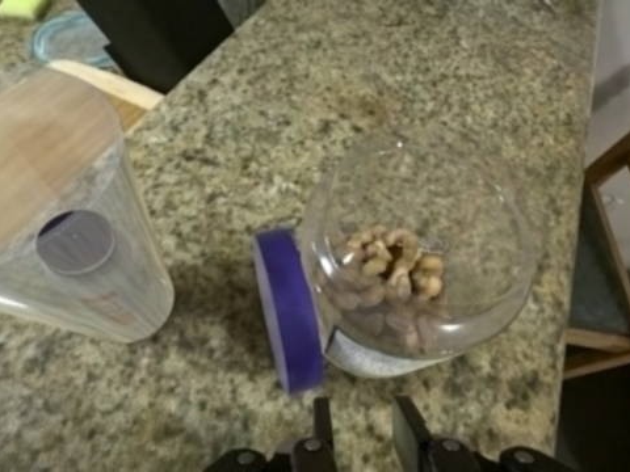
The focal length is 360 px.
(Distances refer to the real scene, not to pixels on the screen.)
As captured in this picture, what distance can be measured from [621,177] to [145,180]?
123.1cm

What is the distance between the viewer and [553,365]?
0.312m

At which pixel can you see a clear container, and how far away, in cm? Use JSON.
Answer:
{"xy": [408, 202], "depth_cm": 28.2}

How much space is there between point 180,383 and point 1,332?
5.92 inches

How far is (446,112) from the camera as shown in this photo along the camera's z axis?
46.1cm

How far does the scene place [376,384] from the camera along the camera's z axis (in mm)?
292

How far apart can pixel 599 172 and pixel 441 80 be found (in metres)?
0.652

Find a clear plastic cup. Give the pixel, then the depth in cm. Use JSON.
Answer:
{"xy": [26, 157], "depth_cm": 21.0}

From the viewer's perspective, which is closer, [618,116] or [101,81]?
[101,81]

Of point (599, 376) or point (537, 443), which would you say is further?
point (599, 376)

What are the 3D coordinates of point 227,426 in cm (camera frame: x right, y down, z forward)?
(-6.5, 14.1, 26.9)

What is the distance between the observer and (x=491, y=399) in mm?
294

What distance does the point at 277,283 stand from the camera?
8.15 inches

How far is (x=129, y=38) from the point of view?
0.508 metres

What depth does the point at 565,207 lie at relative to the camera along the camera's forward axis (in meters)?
0.399

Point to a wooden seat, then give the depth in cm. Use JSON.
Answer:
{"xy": [599, 273], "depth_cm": 75.6}

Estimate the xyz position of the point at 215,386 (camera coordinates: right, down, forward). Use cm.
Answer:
(-7.8, 11.7, 28.1)

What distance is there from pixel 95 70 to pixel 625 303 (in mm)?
1066

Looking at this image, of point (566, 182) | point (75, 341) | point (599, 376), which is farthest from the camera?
point (599, 376)

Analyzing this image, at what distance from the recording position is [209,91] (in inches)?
17.50
